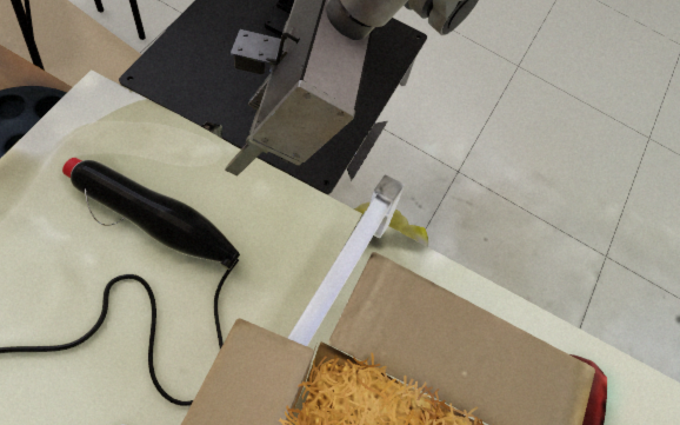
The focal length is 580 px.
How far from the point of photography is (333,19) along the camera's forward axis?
0.396 meters

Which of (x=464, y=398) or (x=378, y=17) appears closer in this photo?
(x=378, y=17)

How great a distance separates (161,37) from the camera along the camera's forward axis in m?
1.282

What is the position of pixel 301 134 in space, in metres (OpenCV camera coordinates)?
(-0.026, -0.054, 0.404)

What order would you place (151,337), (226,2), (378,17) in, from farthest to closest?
1. (226,2)
2. (151,337)
3. (378,17)

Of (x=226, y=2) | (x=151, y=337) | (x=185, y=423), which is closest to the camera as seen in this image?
(x=185, y=423)

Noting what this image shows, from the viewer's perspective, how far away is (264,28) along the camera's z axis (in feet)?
4.349

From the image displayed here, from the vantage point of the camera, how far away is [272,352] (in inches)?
17.28

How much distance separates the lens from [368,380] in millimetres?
426

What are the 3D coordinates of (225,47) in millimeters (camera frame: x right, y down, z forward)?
(-252, -364, 1291)

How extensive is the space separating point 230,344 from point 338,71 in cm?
21.8

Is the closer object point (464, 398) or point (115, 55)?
point (464, 398)

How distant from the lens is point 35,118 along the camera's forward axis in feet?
2.519

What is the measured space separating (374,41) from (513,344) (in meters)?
1.033

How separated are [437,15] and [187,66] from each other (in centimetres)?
82.0

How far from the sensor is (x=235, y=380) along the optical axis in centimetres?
43.5

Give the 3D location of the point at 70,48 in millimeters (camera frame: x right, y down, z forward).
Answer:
(-738, -451, 1640)

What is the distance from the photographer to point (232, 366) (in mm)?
441

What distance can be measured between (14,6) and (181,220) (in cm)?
102.6

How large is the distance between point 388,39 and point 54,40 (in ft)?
3.099

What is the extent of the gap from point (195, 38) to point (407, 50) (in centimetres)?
47.9

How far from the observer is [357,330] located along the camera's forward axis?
1.448ft

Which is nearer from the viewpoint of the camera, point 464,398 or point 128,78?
point 464,398
